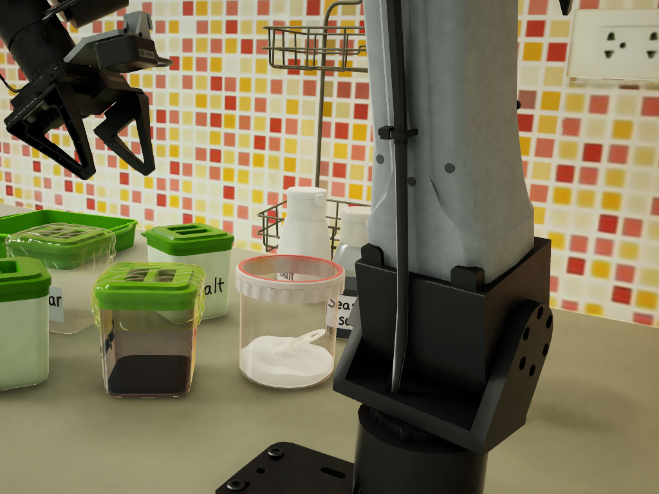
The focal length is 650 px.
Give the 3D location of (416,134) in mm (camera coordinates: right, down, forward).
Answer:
(34, -44, 254)

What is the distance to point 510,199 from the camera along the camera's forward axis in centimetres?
27.2

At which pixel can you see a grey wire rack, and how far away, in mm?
(317, 175), 846 mm

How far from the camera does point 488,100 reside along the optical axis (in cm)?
25.2

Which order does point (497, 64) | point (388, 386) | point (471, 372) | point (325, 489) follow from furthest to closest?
point (325, 489), point (388, 386), point (471, 372), point (497, 64)

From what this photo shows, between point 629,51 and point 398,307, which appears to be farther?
point 629,51

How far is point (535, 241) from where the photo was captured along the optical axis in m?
0.298

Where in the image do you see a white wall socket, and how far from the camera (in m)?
(598,53), 0.667 m

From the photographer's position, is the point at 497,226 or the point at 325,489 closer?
the point at 497,226

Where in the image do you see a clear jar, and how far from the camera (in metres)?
[291,336], 0.490 metres

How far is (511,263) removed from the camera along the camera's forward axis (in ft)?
0.908

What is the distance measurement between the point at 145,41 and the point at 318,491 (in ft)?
1.429

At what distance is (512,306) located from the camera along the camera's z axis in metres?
0.280

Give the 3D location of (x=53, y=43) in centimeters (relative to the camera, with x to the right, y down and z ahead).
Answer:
(-25.9, -19.1, 61.5)

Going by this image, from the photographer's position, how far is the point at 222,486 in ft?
1.133

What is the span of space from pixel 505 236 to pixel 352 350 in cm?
9.5

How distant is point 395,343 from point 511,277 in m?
0.060

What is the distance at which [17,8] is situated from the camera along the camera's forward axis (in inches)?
24.10

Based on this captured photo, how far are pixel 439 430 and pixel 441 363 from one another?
0.029m

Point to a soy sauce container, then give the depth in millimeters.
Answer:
[172, 307], 457 millimeters

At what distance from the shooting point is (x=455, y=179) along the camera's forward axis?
254mm
